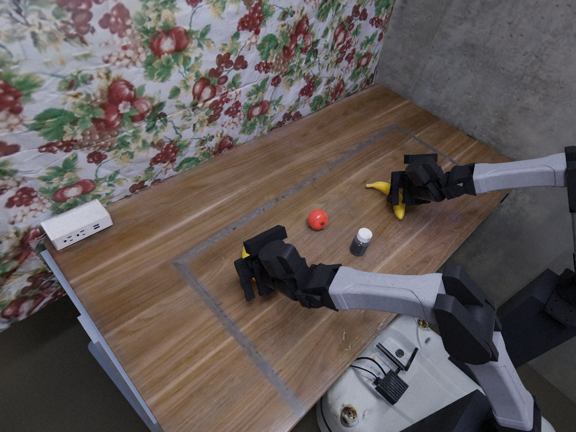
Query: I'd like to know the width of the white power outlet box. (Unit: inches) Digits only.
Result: 3.2
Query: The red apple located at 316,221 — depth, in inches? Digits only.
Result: 39.7
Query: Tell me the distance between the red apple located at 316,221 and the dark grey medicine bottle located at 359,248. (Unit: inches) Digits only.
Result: 5.4
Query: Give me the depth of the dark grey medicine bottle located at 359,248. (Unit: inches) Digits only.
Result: 38.3
